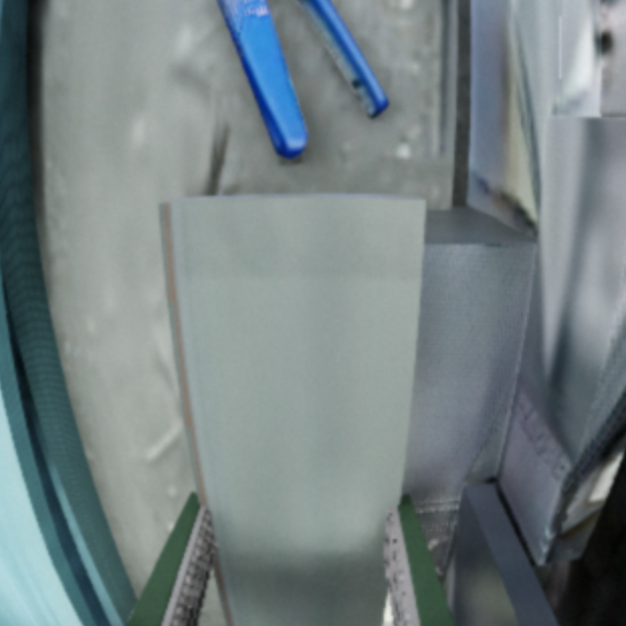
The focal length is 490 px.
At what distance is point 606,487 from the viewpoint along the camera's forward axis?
5.57 inches

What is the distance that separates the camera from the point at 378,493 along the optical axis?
14.3 cm

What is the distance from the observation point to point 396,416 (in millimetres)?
133

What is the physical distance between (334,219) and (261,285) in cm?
2.4

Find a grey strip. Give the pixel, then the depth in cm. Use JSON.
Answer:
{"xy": [247, 328], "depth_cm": 12.5}

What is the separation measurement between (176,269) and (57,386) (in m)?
0.186

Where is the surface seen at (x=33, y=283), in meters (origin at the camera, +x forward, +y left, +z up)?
(0.230, 0.148, 0.018)

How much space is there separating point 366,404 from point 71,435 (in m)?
0.221

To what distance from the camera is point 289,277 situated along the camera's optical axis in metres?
0.120

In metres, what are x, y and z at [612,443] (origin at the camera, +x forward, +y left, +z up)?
(0.134, -0.098, -0.041)

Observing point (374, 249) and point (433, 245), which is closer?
point (374, 249)

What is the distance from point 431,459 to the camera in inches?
7.89

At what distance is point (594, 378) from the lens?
12.8 cm

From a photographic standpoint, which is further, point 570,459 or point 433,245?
point 433,245

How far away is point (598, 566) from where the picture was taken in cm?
25.4

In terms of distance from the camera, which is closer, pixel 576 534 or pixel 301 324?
pixel 301 324

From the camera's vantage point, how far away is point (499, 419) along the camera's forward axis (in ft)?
0.637

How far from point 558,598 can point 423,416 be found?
0.187 meters
